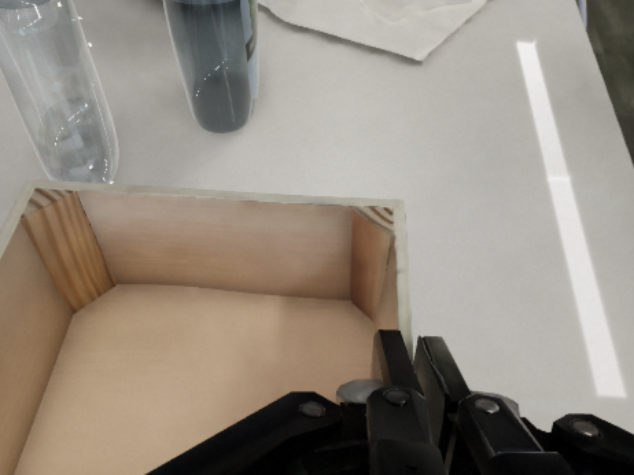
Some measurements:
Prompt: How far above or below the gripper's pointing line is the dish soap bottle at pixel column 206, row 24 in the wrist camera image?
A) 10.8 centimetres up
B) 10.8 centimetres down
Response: A) 10.8 centimetres up

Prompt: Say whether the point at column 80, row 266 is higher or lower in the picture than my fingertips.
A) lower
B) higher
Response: B) higher

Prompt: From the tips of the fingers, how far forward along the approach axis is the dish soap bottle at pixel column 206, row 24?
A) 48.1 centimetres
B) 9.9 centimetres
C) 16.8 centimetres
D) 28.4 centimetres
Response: C) 16.8 centimetres

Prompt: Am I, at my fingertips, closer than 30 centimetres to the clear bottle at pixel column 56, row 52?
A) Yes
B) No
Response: A) Yes

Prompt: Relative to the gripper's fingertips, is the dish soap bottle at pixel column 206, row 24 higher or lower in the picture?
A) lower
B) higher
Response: B) higher

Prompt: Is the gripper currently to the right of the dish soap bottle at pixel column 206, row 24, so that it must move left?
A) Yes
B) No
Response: A) Yes

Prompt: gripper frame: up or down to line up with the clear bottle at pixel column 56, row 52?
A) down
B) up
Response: B) up

